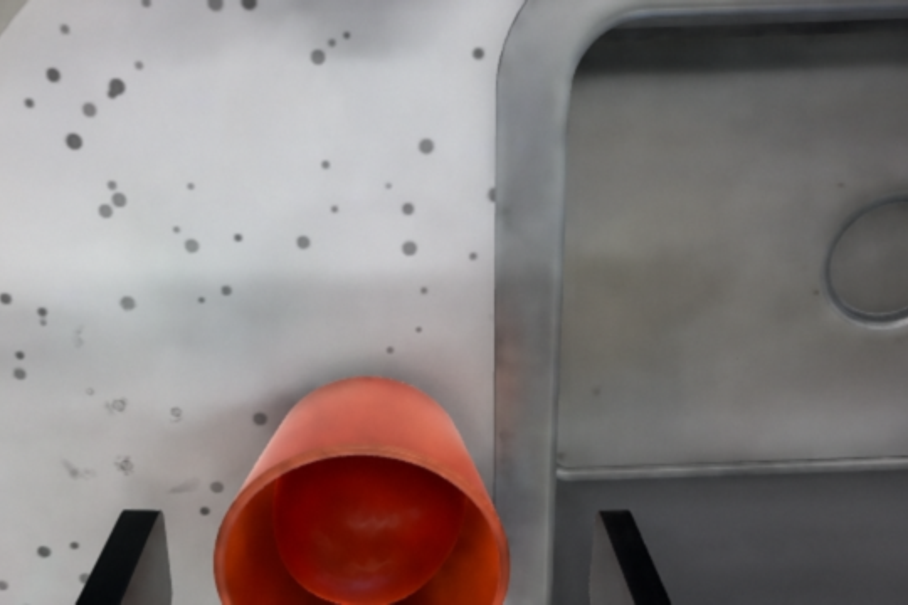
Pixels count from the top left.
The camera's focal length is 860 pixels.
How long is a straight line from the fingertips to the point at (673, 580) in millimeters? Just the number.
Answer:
112
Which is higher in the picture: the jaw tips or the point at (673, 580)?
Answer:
the jaw tips
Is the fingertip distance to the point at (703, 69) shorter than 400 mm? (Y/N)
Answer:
Y
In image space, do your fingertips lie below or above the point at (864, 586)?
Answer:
above
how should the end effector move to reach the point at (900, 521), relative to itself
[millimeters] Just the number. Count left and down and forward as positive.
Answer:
(-155, 56, 68)
